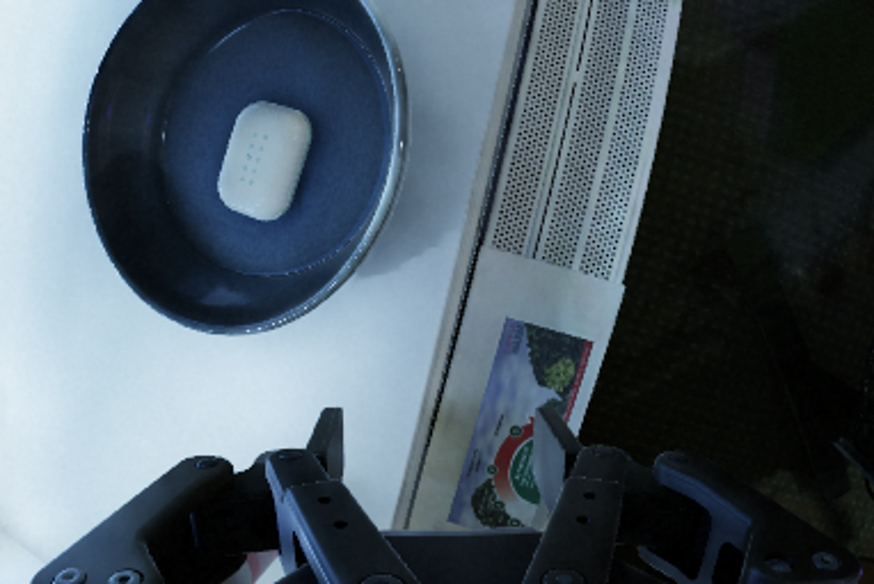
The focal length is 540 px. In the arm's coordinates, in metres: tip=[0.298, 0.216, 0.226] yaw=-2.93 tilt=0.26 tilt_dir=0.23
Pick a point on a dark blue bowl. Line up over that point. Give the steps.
Dark blue bowl: at (268, 51)
Where the gripper would land: (509, 306)
Error right in the image: about -0.113 m
Error up in the image: about 0.162 m
Image right, in the arm's axes = (cos(yaw), sin(yaw)) = (cos(-2.93), sin(-2.93)) = (-0.978, -0.210)
Image up, in the arm's axes = (-sin(yaw), cos(yaw)) = (0.210, -0.978)
Move = error right * image right + error up * image up = -0.113 * (-0.978, -0.210) + 0.162 * (0.210, -0.978) = (0.145, -0.135) m
Goal = tip + move = (0.298, 0.216) + (0.145, -0.135) = (0.443, 0.081) m
Length of the move = sqrt(0.145^2 + (-0.135)^2) = 0.198 m
Lined up before moving (within 0.02 m)? 0.198 >= 0.02, so no
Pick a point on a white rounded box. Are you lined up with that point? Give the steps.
White rounded box: at (268, 182)
Where the gripper would land: (509, 306)
Error right in the image: about -0.106 m
Error up in the image: about 0.088 m
Image right, in the arm's axes = (cos(yaw), sin(yaw)) = (cos(-2.93), sin(-2.93)) = (-0.978, -0.210)
Image up, in the arm's axes = (-sin(yaw), cos(yaw)) = (0.210, -0.978)
Move = error right * image right + error up * image up = -0.106 * (-0.978, -0.210) + 0.088 * (0.210, -0.978) = (0.122, -0.064) m
Goal = tip + move = (0.298, 0.216) + (0.122, -0.064) = (0.420, 0.152) m
Length of the move = sqrt(0.122^2 + (-0.064)^2) = 0.138 m
Lined up (within 0.02 m)? 0.138 >= 0.02, so no
